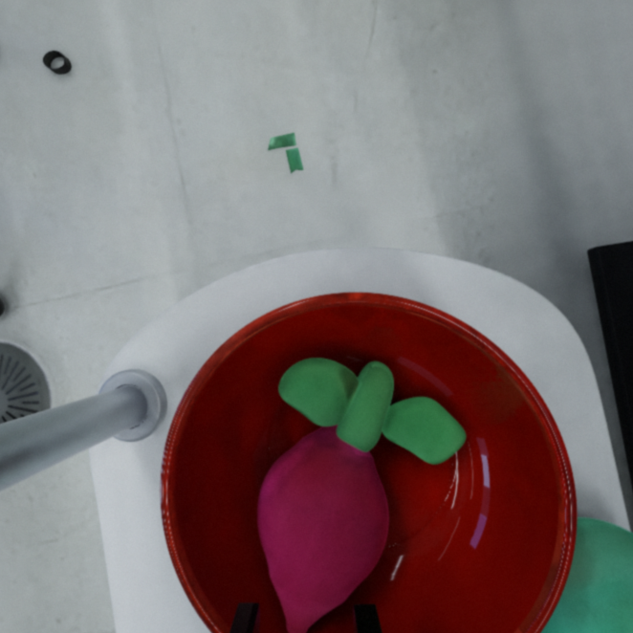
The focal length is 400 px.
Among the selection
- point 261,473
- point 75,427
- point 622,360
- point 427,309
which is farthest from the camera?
point 622,360

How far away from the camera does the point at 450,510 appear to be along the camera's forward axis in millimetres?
195

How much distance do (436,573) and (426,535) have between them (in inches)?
0.59

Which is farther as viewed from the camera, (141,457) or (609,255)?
(609,255)

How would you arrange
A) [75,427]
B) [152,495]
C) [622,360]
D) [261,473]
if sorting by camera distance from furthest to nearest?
[622,360] > [152,495] > [261,473] > [75,427]

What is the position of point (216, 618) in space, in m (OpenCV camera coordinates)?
(-0.040, 0.120, 0.165)

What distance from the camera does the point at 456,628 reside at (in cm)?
16.8

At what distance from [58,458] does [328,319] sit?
0.435ft

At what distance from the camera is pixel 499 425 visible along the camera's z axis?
6.90 inches

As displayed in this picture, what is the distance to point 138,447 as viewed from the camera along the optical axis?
0.251 meters

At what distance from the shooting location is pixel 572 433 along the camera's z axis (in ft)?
0.721

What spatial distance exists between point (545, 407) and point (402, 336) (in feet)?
0.203

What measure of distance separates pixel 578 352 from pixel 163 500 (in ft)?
0.718

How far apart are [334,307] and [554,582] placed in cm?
12.7

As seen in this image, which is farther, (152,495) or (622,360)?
(622,360)

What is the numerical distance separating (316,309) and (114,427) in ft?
0.439

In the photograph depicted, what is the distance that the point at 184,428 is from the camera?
0.550 feet

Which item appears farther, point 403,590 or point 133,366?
point 133,366

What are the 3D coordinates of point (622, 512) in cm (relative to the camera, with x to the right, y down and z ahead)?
(16.3, 10.3, 21.7)

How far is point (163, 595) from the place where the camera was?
24.9 centimetres

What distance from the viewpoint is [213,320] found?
0.244 m

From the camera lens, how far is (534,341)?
0.727 ft

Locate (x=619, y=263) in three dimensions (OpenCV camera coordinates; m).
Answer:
(0.433, -0.077, 0.569)
